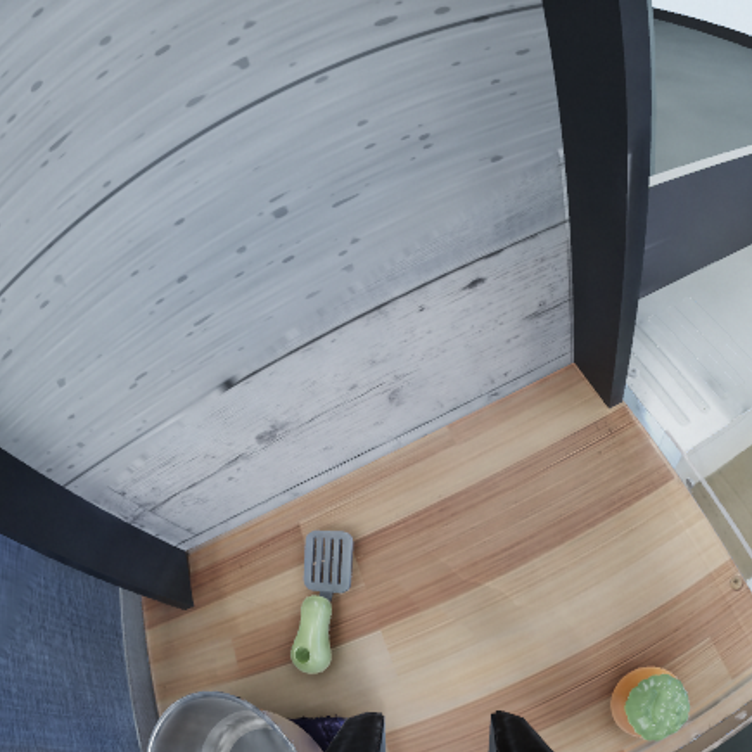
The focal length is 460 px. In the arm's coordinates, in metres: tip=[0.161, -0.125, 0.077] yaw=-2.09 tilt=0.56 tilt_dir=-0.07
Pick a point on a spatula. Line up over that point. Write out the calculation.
Spatula: pixel (305, 649)
Spot straight below the gripper: (476, 713)
Offset right in the picture ≈ -0.099 m
Offset up in the picture ≈ 0.036 m
Picture right, in the arm's axes = (cos(yaw), sin(yaw)) = (cos(-2.09), sin(-2.09)) = (-0.496, -0.868)
Picture up, in the arm's axes = (-sin(yaw), cos(yaw)) = (0.868, -0.496)
Move = offset right · picture right + offset up · picture up = -0.099 · (-0.496, -0.868) + 0.036 · (0.868, -0.496) = (0.080, 0.068) m
Goal = tip + move = (0.161, -0.125) + (0.080, 0.068) = (0.241, -0.057) m
Length of the move = √(0.080² + 0.068²) = 0.105 m
Already lined up (within 0.02 m)? 0.105 ≥ 0.02, so no
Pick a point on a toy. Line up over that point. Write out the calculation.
Toy: pixel (643, 702)
Spot straight below the gripper: (476, 713)
Offset right in the picture ≈ 0.082 m
Offset up in the picture ≈ 0.002 m
Picture right, in the arm's axes = (cos(yaw), sin(yaw)) = (cos(-2.09), sin(-2.09)) = (-0.496, -0.868)
Picture up, in the arm's axes = (-sin(yaw), cos(yaw)) = (0.868, -0.496)
Move = offset right · picture right + offset up · picture up = 0.082 · (-0.496, -0.868) + 0.002 · (0.868, -0.496) = (-0.039, -0.072) m
Goal = tip + move = (0.161, -0.125) + (-0.039, -0.072) = (0.122, -0.197) m
Length of the move = √((-0.039)² + (-0.072)²) = 0.082 m
Already lined up (within 0.02 m)? 0.082 ≥ 0.02, so no
